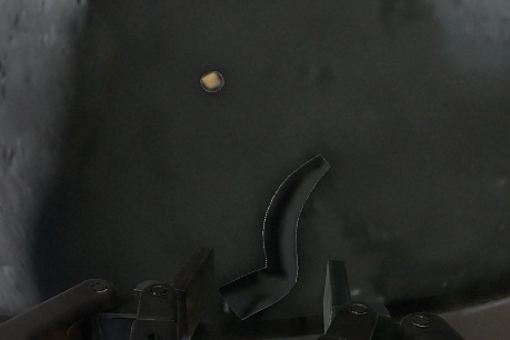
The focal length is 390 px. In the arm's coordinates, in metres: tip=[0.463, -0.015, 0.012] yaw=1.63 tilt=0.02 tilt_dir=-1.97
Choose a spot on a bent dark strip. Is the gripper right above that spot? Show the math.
Bent dark strip: pixel (278, 246)
Where the gripper would land: (282, 230)
Offset right in the image ≈ -0.002 m
Offset up in the image ≈ -0.009 m
Image right, in the arm's axes = (cos(yaw), sin(yaw)) = (cos(1.63), sin(1.63)) = (-0.059, 0.998)
Image up, in the arm's axes = (-sin(yaw), cos(yaw)) = (-0.998, -0.059)
Move = offset right × image right + offset up × image up = -0.002 × (-0.059, 0.998) + (-0.009) × (-0.998, -0.059) = (0.009, -0.001) m
Goal = tip + move = (0.463, -0.015) + (0.009, -0.001) = (0.472, -0.016) m
Length of the move = √(0.009² + (-0.001)²) = 0.009 m
Lined up (within 0.02 m)? 0.009 < 0.02, so yes
